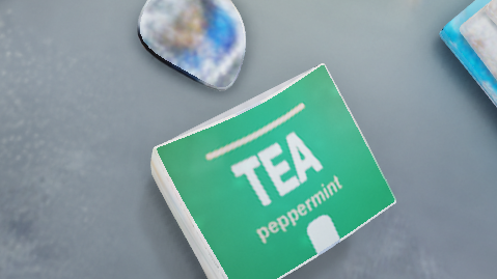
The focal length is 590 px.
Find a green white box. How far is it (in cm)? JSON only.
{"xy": [240, 222], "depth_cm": 23.6}
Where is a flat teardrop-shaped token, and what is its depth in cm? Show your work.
Location: (178, 16)
Edges: (147, 1), (243, 54)
Size in the image = sqrt((243 - 147)^2 + (54 - 1)^2) = 110 px
Physical size ≈ 6.1 cm
Distance = focal length * physical size / size in the image = 590 * 6.1 / 110 = 32.7 cm
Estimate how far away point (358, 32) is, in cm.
36.0
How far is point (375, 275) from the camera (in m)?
0.323
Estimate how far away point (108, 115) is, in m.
0.305
